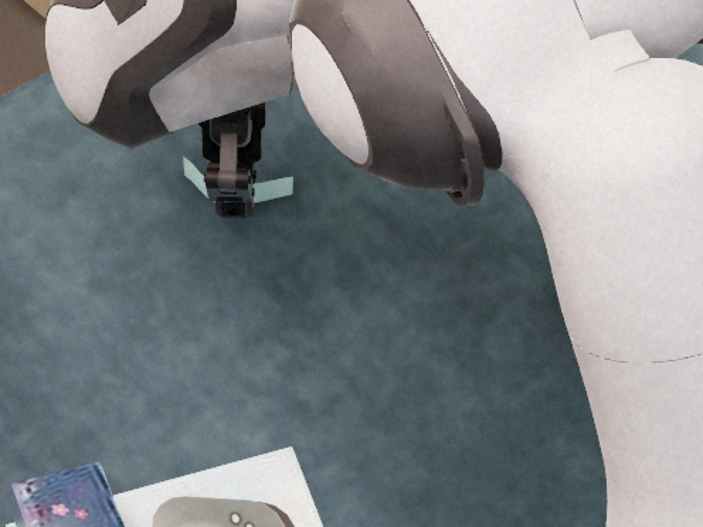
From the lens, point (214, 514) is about 2.2 m away.
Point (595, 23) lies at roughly 1.8 m from the camera.
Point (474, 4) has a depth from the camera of 1.8 m.
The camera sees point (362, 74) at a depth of 1.8 m.
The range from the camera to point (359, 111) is 1.8 m.
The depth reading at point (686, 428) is 1.8 m.
